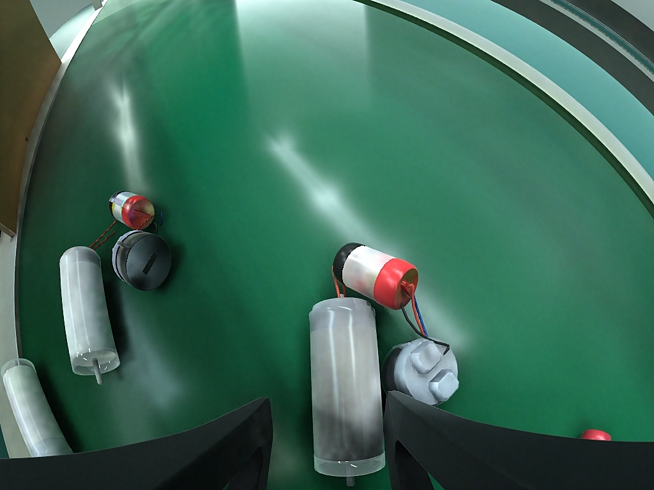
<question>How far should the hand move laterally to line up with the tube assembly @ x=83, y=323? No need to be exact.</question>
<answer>9 cm left.</answer>
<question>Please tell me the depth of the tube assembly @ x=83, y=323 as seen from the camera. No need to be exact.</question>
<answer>8 cm.</answer>
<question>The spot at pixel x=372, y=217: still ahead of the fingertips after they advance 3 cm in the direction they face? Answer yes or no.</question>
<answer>Yes.</answer>
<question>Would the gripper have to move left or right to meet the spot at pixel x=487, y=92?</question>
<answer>Right.</answer>
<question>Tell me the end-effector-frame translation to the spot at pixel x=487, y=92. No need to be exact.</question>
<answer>12 cm right / 15 cm up / 11 cm forward.</answer>
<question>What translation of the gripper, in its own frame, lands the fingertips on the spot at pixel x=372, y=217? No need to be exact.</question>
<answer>2 cm right / 6 cm up / 5 cm forward.</answer>
